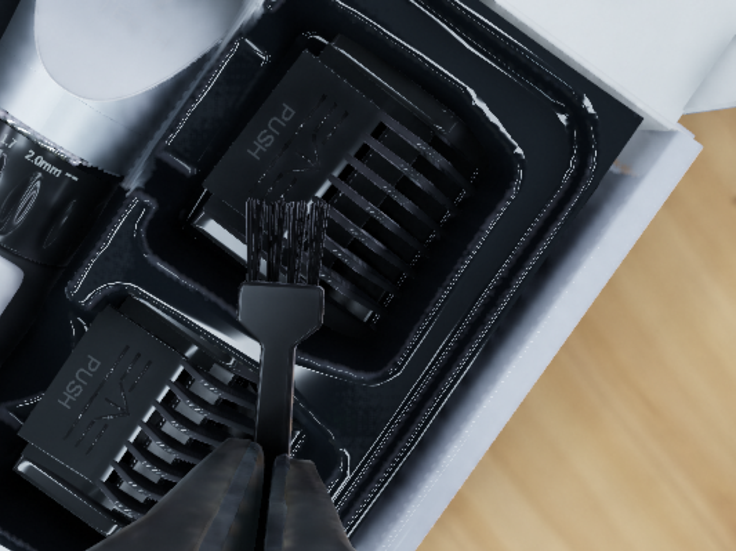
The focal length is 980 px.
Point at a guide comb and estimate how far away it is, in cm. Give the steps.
Position in the image: (358, 95)
Edges: (252, 116), (430, 250)
Size in pixels = √((430 − 252)² + (250 − 116)²) = 223 px
Real size ≈ 4.3 cm
Depth = focal length × real size ÷ size in pixels = 980 × 4.3 ÷ 223 = 18.9 cm
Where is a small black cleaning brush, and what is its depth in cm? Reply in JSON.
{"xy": [283, 310], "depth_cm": 14.7}
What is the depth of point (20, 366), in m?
0.205
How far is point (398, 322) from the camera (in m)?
0.191
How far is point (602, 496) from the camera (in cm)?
24.9
